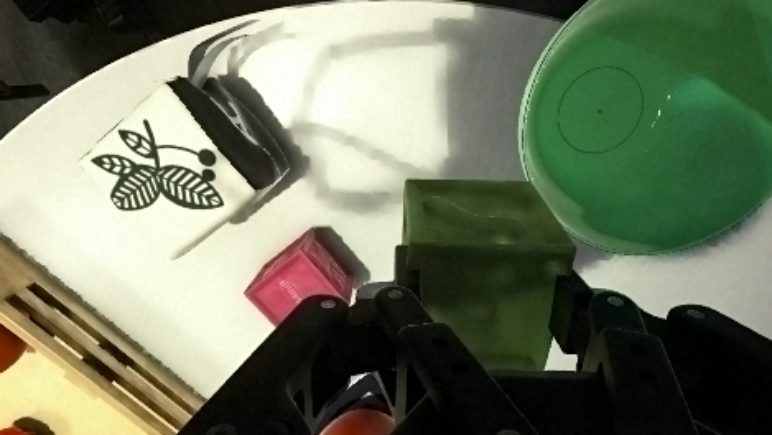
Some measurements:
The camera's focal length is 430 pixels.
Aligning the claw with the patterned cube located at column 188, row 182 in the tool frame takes 0.15 m left and 0.01 m up.
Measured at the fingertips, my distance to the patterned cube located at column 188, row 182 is 0.17 m.
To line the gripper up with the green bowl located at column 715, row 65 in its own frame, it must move 0.07 m up.
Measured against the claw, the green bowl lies right.
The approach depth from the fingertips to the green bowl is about 0.14 m.
